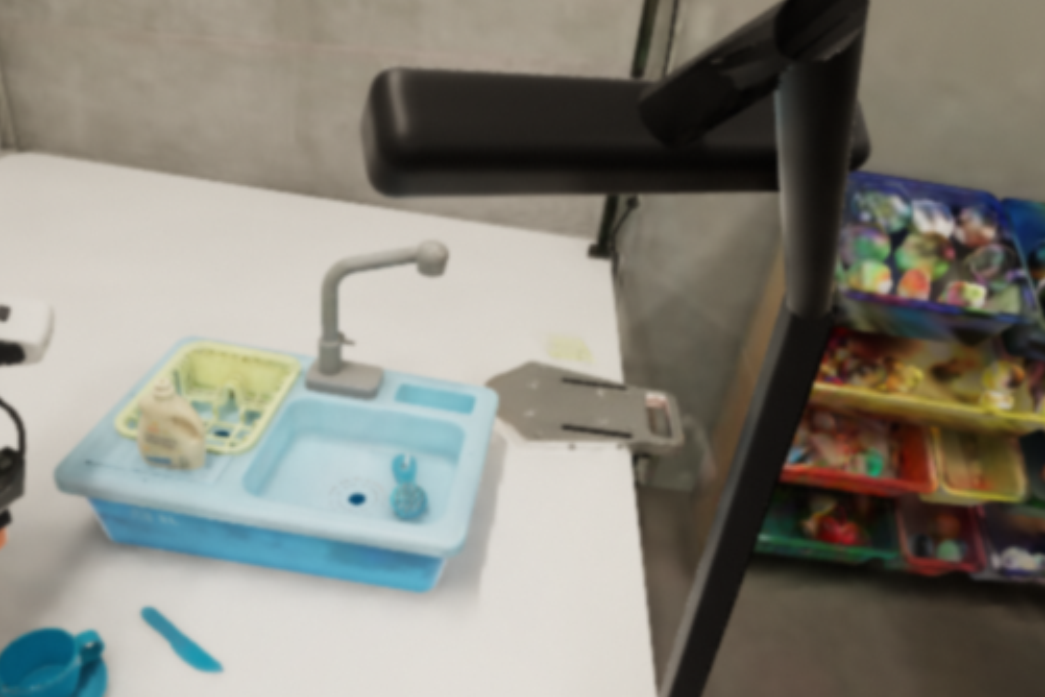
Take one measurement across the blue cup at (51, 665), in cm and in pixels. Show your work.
Physical size ≈ 6.2 cm
Endpoints: (23, 636), (74, 688)
Apparent size = √((74 - 23)² + (688 - 636)²) = 73 px
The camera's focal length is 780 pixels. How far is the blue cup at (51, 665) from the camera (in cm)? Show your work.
Depth = focal length × physical size / apparent size = 780 × 6.2 / 73 = 66.2 cm
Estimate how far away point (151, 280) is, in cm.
121.7
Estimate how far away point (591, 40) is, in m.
1.405
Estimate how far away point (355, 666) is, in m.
0.713
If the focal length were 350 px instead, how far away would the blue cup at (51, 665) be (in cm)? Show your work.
Depth = focal length × physical size / apparent size = 350 × 6.2 / 73 = 29.7 cm
